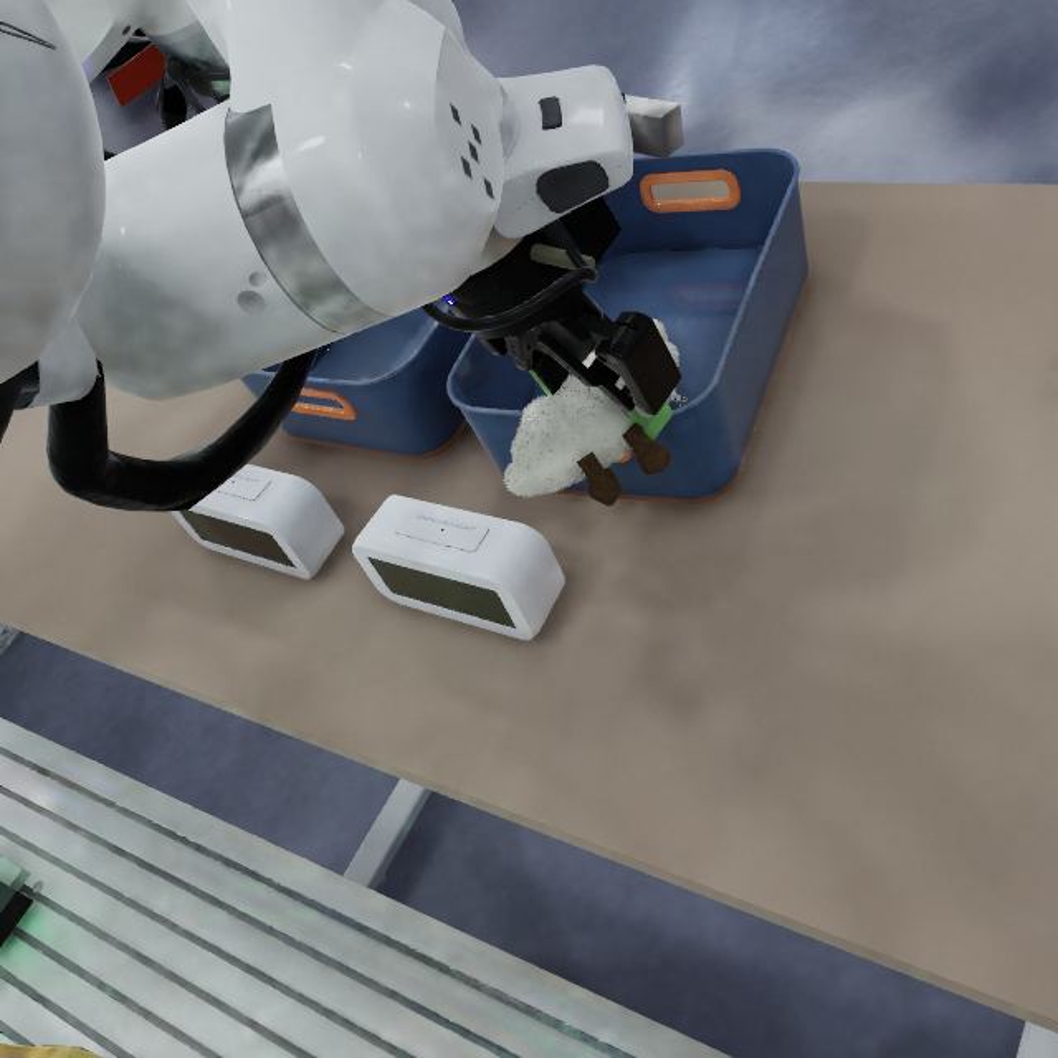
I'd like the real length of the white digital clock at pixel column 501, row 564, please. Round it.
6 inches
